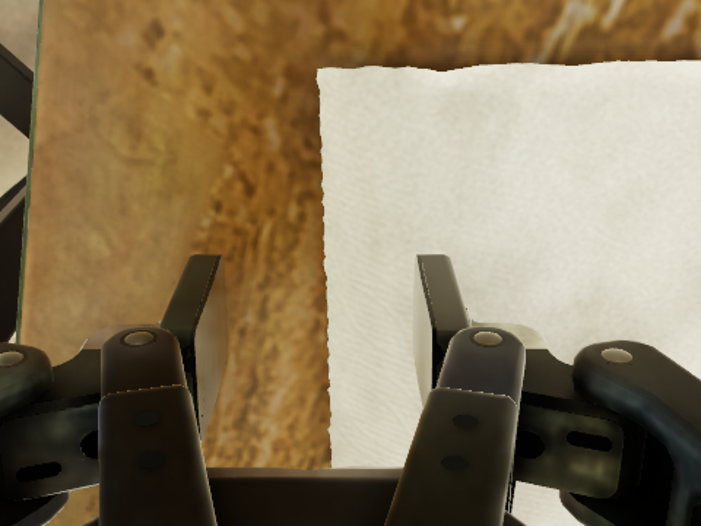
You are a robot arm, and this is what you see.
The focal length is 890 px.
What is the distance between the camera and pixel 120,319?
210 mm.

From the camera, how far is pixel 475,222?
191 mm.

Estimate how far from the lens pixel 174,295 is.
159 mm.

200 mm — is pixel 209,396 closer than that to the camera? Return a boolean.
True

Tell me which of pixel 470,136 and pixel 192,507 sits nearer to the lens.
Pixel 192,507.

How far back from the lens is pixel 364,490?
107 mm.

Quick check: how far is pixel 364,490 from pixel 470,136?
95 mm.

